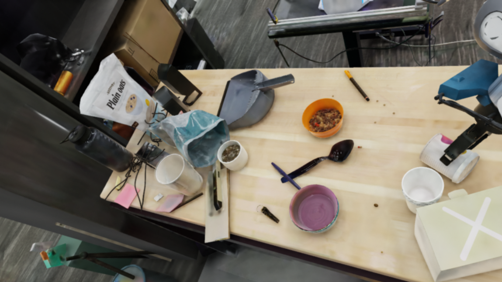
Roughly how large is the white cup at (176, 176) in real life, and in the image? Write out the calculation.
True span ≈ 14.5 cm
Opposite edges: (160, 160), (194, 194)
Apparent span = √((194 - 160)² + (194 - 160)²) = 48 px
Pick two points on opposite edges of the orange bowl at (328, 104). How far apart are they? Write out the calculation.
True span ≈ 11.9 cm
Opposite edges: (322, 98), (322, 137)
Apparent span = 137 - 98 = 39 px
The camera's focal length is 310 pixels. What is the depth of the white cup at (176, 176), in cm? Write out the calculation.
Depth = focal length · true span / apparent span = 310 · 14.5 / 48 = 93.6 cm
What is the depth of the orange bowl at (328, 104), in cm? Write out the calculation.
Depth = focal length · true span / apparent span = 310 · 11.9 / 39 = 94.6 cm
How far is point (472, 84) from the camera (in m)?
0.550
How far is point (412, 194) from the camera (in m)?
0.714
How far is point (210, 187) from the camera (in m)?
0.962
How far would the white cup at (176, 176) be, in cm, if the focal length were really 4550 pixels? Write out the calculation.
Depth = focal length · true span / apparent span = 4550 · 14.5 / 48 = 1374.5 cm
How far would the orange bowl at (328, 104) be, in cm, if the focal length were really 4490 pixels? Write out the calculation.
Depth = focal length · true span / apparent span = 4490 · 11.9 / 39 = 1370.0 cm
